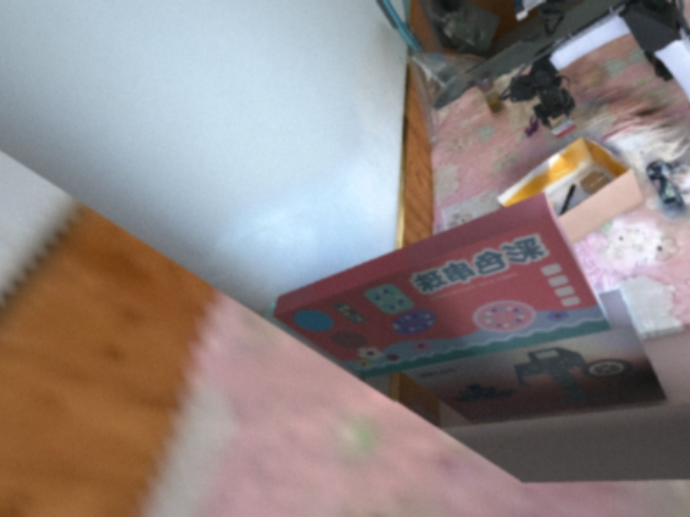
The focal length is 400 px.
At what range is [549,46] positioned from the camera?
3.456 ft

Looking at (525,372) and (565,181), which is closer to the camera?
(525,372)

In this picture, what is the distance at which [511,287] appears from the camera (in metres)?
0.596

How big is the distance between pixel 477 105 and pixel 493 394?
4.731 feet

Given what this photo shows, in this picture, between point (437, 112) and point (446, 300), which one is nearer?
point (446, 300)

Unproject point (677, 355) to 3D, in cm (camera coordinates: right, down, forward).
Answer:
(73.3, 21.2, 85.0)

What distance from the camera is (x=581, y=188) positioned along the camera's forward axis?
123.4cm

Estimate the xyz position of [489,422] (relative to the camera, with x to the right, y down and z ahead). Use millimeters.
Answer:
(385, 429, 1026)

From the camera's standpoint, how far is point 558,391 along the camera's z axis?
84.4 centimetres

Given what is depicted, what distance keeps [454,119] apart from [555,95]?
812 millimetres

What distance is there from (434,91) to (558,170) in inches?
43.30

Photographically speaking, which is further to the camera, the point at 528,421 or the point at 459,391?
the point at 528,421

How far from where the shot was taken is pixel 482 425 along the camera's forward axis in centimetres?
104.6

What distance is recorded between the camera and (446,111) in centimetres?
198.6

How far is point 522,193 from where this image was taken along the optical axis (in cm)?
129.0

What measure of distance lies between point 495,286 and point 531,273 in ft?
0.182

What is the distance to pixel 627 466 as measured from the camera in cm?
115.7
